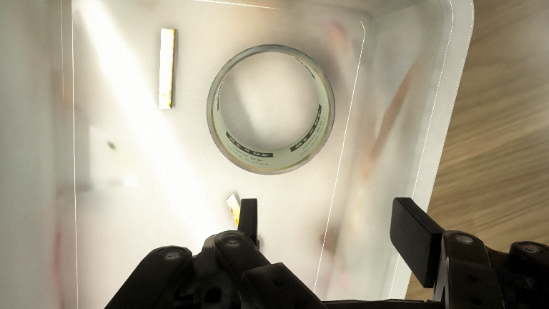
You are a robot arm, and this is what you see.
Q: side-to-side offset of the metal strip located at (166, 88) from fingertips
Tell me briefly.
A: About 3.9 inches to the left.
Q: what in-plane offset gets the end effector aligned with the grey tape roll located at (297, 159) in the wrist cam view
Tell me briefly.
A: You'd go 0.2 inches to the left and 0.1 inches up.
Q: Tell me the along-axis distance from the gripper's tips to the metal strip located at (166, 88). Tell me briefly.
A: Around 4.6 inches to go.
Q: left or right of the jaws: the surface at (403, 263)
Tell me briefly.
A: Right, I think.
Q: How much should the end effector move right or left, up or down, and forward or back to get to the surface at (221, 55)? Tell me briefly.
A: Move 2.3 inches to the left, 2.8 inches up and 4.8 inches forward.
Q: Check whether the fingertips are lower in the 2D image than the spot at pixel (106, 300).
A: No.
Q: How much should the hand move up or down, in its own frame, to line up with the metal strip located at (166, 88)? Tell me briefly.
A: I'd say 1.8 inches up.
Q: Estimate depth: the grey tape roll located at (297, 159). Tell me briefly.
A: 9.8 inches or so.
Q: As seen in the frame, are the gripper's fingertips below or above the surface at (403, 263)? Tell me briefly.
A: The gripper's fingertips appear above the surface at (403, 263) in the frame.
